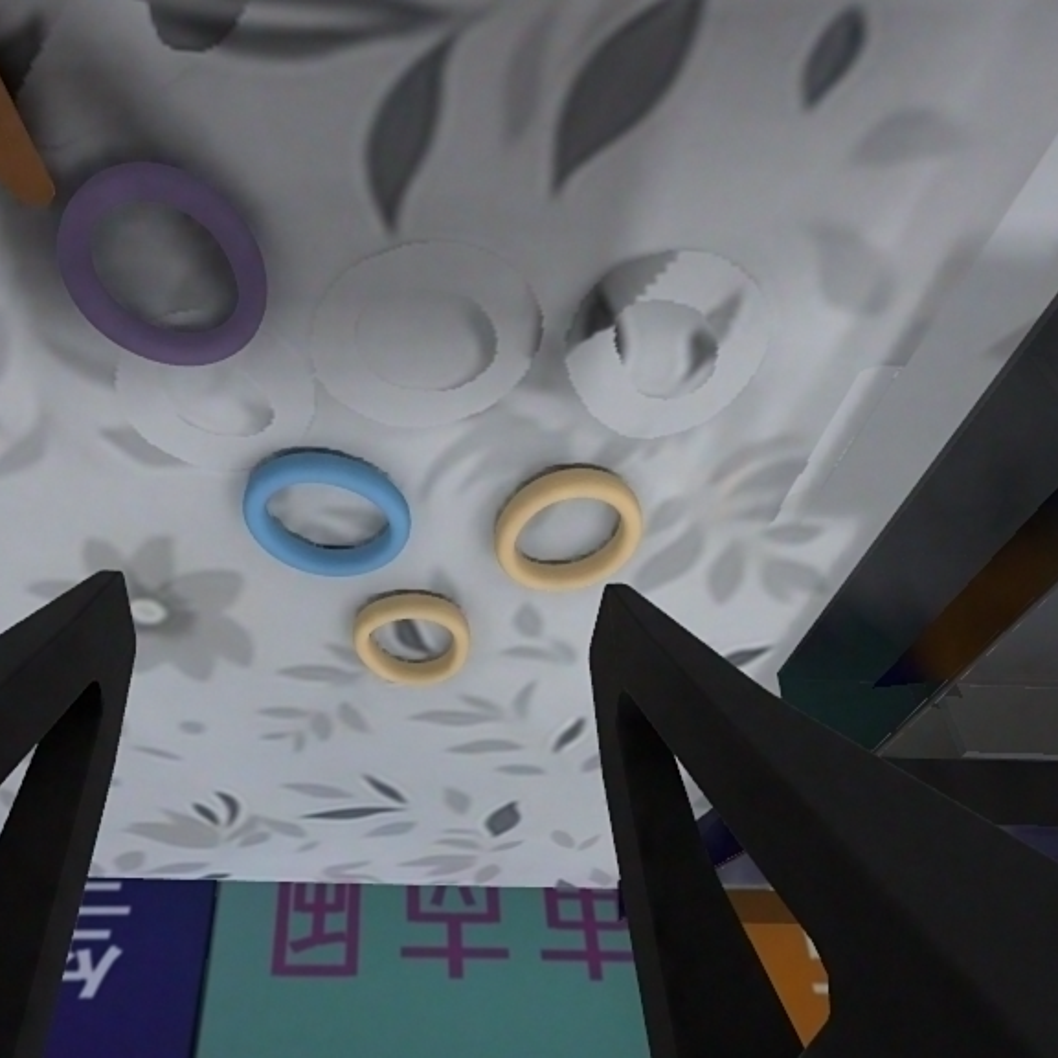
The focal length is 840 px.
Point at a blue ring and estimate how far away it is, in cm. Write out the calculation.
Pixel: (335, 564)
Edge pixels: (244, 494), (409, 536)
Size in pixels = √((409 - 244)² + (536 - 494)²) = 170 px
Real size ≈ 4.1 cm
Depth = focal length · real size / size in pixels = 840 · 4.1 / 170 = 20.3 cm
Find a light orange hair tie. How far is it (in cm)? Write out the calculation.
Pixel: (559, 491)
Edge pixels: (496, 554), (639, 506)
Size in pixels = √((639 - 496)² + (554 - 506)²) = 151 px
Real size ≈ 3.7 cm
Depth = focal length · real size / size in pixels = 840 · 3.7 / 151 = 20.6 cm
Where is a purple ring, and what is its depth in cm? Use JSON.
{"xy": [197, 351], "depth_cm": 16.7}
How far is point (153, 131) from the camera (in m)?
0.142
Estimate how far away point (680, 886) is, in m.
0.097
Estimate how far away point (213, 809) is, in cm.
34.9
